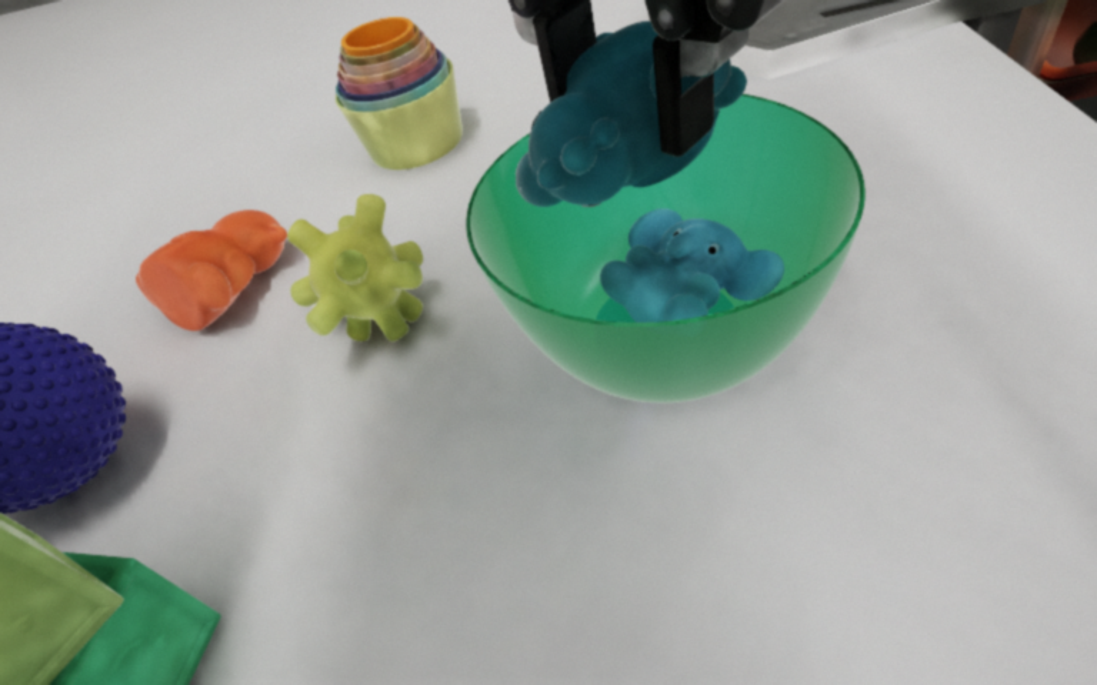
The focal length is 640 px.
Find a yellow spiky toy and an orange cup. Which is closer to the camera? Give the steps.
Yellow spiky toy: pixel (359, 281), depth ≈ 30.4 cm
Orange cup: pixel (370, 32), depth ≈ 44.2 cm
Comparison: 30.4 < 44.2
Closer to the camera: yellow spiky toy
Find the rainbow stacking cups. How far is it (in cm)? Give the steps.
Location: (417, 136)
Edge pixels: (357, 137), (458, 103)
Size in pixels = √((458 − 357)² + (137 − 103)²) = 107 px
Actual size ≈ 7.5 cm
Distance = focal length × actual size ÷ size in pixels = 640 × 7.5 ÷ 107 = 44.9 cm
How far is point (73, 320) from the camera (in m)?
0.411
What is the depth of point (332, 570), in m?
0.258
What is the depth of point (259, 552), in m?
0.269
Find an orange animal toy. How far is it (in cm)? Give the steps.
Location: (177, 271)
Edge pixels: (159, 309), (260, 211)
Size in pixels = √((260 − 159)² + (309 − 211)²) = 141 px
Actual size ≈ 8.2 cm
Distance = focal length × actual size ÷ size in pixels = 640 × 8.2 ÷ 141 = 37.2 cm
